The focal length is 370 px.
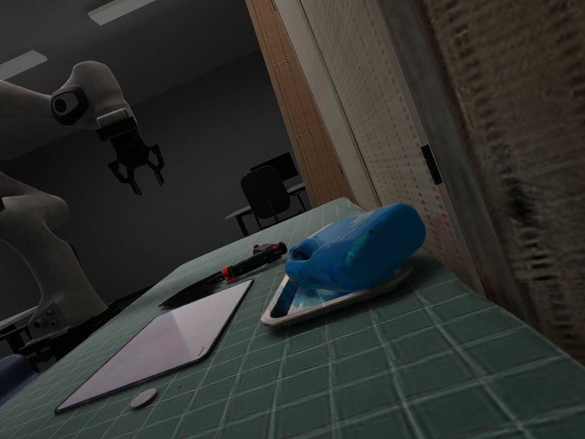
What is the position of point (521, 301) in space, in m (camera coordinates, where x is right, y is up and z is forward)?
(0.226, -0.081, 0.365)

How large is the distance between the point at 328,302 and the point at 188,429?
0.18 metres

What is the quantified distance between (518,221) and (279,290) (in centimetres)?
30.8

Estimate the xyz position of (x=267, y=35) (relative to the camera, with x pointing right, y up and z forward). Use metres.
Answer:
(-0.108, 0.803, 1.611)

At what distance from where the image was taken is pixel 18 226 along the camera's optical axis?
0.93 metres

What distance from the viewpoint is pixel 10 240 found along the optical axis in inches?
37.31

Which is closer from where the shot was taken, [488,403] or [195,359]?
[488,403]

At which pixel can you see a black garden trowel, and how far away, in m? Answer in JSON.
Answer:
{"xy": [243, 270], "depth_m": 0.787}

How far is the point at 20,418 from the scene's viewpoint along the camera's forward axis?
0.52 m

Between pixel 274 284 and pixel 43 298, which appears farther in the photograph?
pixel 43 298

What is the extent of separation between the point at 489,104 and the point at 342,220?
25.1 cm

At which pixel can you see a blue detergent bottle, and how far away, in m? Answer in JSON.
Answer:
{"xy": [345, 251], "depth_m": 0.402}

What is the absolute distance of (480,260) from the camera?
37.1cm

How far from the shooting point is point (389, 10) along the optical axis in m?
0.34

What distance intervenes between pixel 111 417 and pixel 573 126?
519 mm

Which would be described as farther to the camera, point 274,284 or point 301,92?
point 301,92

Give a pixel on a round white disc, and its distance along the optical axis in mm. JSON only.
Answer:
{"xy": [144, 400], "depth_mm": 392}

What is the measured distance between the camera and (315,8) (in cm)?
66.8

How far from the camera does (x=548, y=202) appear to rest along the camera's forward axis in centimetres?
32.4

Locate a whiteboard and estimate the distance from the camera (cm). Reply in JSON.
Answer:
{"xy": [191, 343], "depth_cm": 50.7}

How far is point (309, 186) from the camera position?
1.72 metres
